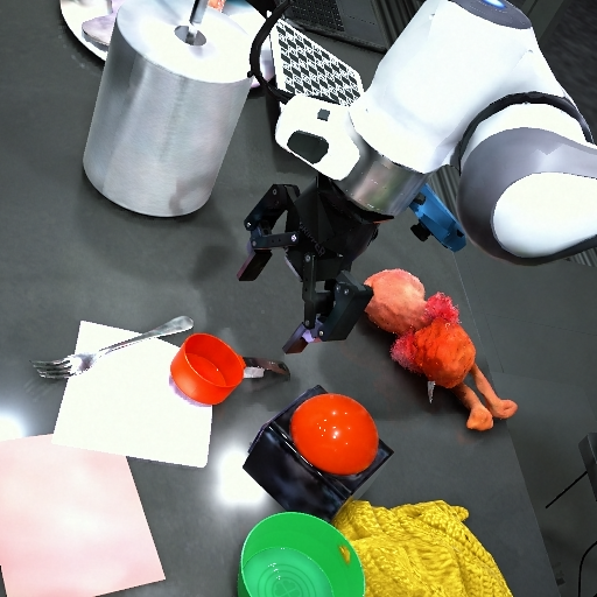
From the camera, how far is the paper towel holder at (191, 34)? That's 103.4 cm.
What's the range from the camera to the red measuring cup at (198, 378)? Estimated at 92.2 cm.
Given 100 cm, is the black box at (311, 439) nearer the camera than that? yes
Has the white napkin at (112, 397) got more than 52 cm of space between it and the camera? yes
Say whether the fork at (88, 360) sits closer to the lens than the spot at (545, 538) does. yes
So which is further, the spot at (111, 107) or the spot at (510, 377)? The spot at (510, 377) is further.
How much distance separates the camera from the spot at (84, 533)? 81.0 cm or so.
